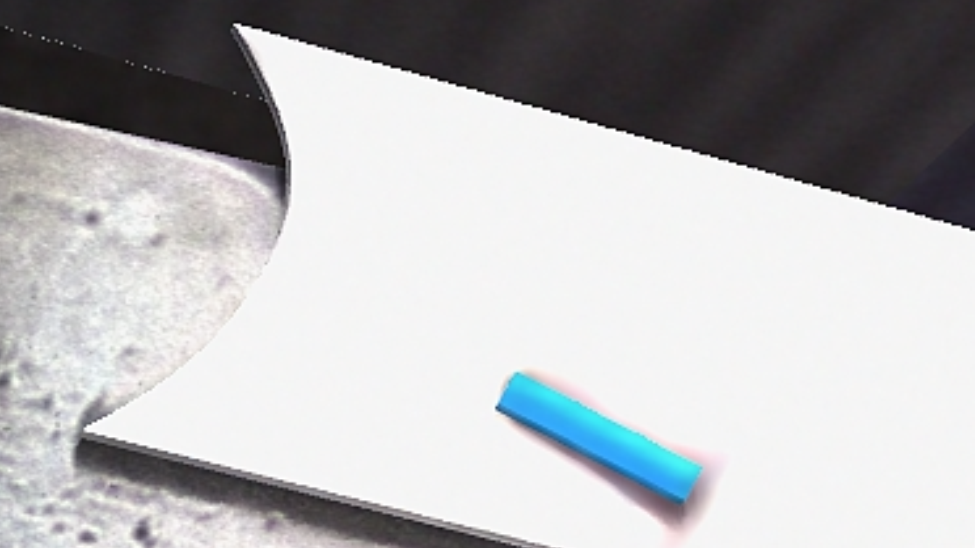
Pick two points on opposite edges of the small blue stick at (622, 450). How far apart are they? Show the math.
Physical size ≈ 10.2 cm
Edges: (506, 390), (691, 486)
Size in the image = sqrt((691 - 506)^2 + (486 - 390)^2) = 208 px
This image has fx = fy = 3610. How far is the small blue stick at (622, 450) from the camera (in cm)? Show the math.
Depth = focal length * physical size / size in the image = 3610 * 10.2 / 208 = 177.0 cm
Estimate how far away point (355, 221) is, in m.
1.78
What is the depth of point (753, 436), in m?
1.80
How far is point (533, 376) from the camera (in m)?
1.78
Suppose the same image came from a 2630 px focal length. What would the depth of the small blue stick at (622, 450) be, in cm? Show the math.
Depth = focal length * physical size / size in the image = 2630 * 10.2 / 208 = 129.0 cm
